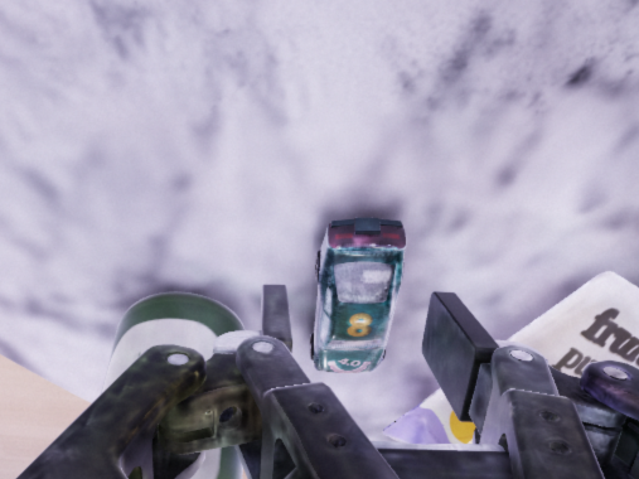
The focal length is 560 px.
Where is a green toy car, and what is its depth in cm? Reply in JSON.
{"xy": [352, 261], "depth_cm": 16.7}
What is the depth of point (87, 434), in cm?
9.3
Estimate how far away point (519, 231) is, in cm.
17.5
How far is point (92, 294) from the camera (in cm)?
19.7
